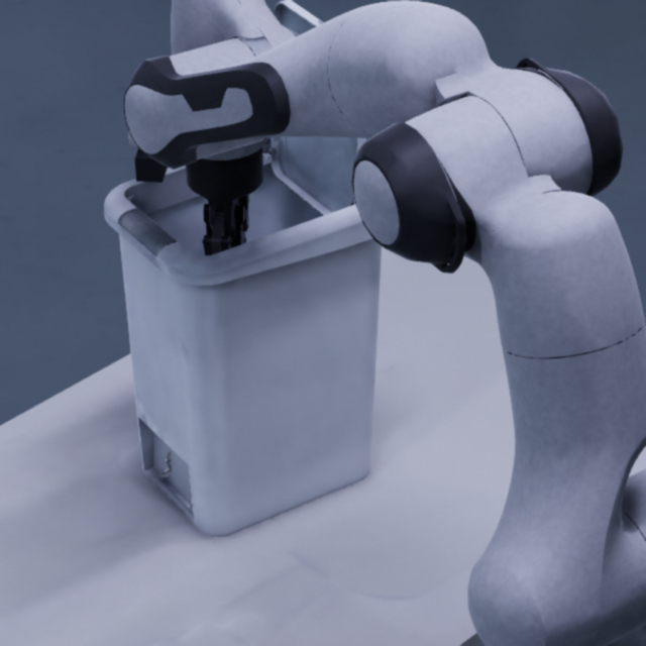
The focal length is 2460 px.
Comparing the surface at (96, 309) with the surface at (280, 539), the object at greater depth is the surface at (96, 309).
In this photo, of the surface at (634, 639) and the surface at (234, 348), the more distant one is the surface at (234, 348).
The surface at (126, 109) lies at roughly 2.19 m from the camera.
Judging by eye, the surface at (159, 628) is 2.38 m from the camera.
The depth of the surface at (522, 320) is 1.82 m.
